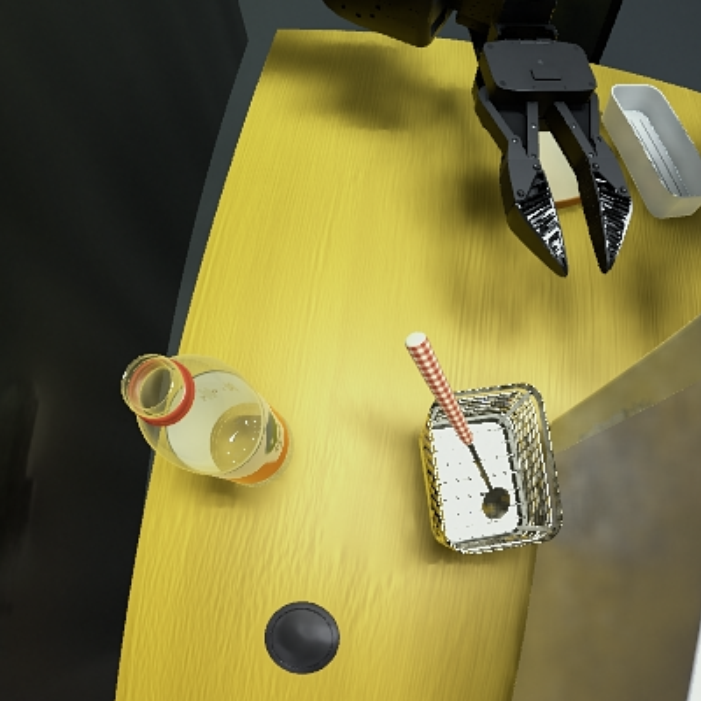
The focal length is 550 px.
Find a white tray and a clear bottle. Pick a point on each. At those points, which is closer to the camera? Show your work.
White tray: pixel (675, 176), depth ≈ 47.9 cm
Clear bottle: pixel (174, 402), depth ≈ 22.7 cm
Depths: 22.7 < 47.9
Answer: clear bottle
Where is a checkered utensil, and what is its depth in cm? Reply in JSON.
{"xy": [451, 407], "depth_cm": 32.3}
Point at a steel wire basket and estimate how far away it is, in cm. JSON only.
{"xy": [453, 521], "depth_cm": 40.3}
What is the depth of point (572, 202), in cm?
46.7
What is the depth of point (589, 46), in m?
0.754
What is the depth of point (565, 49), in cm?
32.1
